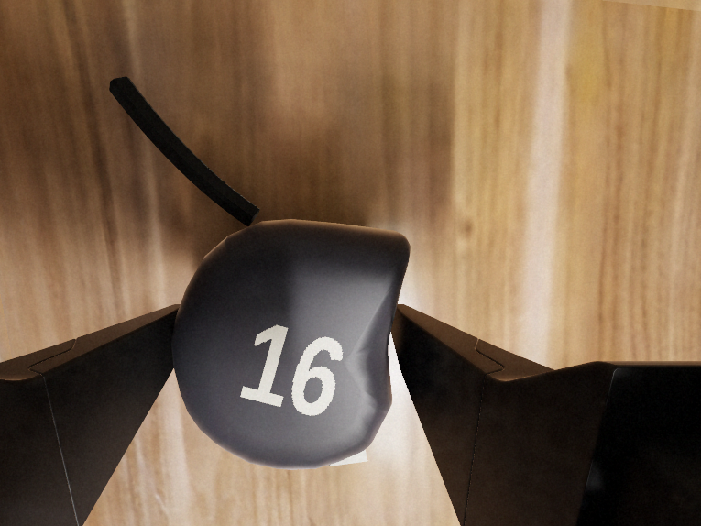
Tell me which of the surface at (156,340) and the surface at (201,460) is more distant from the lens. The surface at (201,460)
What's the z-distance of the surface at (39,160) from the camera? 11.4cm
distance from camera to the surface at (177,29)? 11.0cm
The surface at (624,118) is how far from the camera? 14.0cm
